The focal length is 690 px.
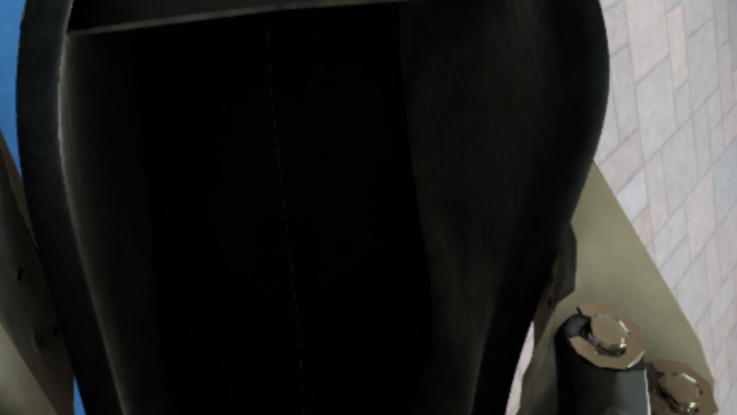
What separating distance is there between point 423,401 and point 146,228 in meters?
0.071

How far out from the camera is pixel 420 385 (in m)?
0.159

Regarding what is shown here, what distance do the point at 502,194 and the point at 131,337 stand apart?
0.243 feet

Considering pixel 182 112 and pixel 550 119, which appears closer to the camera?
pixel 550 119

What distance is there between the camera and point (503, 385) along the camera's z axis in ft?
0.362

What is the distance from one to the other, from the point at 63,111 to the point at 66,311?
0.030 metres

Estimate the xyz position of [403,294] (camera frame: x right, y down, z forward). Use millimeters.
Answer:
(8, 19, 158)

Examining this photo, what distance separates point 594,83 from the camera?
0.081 metres

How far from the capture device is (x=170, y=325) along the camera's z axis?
15.3 centimetres

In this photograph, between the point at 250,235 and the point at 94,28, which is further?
the point at 250,235

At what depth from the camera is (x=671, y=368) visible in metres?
0.089

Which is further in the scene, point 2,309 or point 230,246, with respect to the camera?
point 230,246

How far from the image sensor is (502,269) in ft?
0.358

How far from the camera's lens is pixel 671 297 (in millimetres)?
97

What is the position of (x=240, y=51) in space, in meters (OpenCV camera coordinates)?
(-0.028, -0.035, 0.151)

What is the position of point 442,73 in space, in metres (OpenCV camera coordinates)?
(0.014, -0.025, 0.127)

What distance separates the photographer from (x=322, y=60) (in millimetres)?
153

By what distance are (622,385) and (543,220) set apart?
0.087 ft

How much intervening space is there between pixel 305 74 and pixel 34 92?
0.250 feet

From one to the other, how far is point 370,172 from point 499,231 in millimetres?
50

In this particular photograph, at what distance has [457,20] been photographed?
116mm
